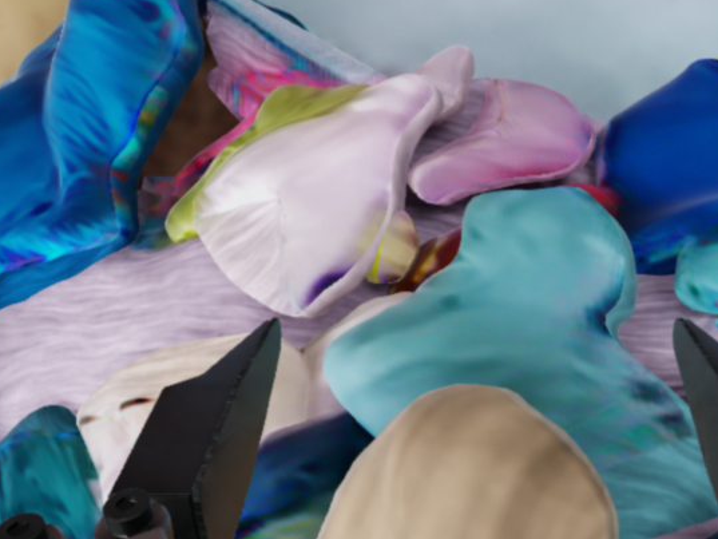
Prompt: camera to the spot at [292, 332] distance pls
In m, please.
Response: The depth is 0.353 m.

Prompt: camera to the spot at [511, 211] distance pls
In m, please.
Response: The depth is 0.304 m.

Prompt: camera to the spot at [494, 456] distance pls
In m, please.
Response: The depth is 0.211 m.

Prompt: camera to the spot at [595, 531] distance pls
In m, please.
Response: The depth is 0.207 m.

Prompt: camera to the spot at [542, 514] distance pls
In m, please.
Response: The depth is 0.209 m.

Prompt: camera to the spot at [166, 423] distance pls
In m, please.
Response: The depth is 0.142 m.

